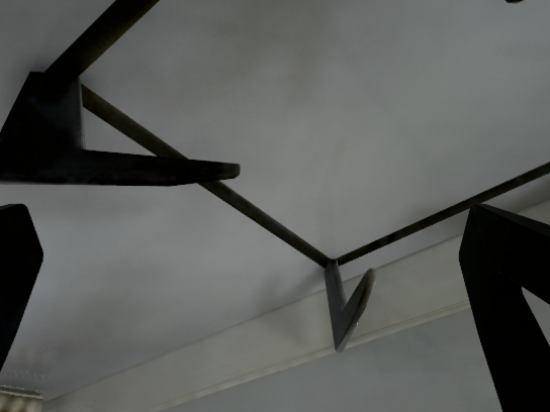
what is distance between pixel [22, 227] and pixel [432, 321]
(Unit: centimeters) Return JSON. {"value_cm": 25.8}
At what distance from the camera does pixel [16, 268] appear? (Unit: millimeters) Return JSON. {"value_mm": 90}
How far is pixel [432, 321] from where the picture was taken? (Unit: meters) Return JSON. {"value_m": 0.290}
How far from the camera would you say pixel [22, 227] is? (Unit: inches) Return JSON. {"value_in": 3.6}
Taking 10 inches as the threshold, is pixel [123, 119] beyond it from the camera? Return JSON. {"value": false}
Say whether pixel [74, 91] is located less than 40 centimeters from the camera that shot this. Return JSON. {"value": true}
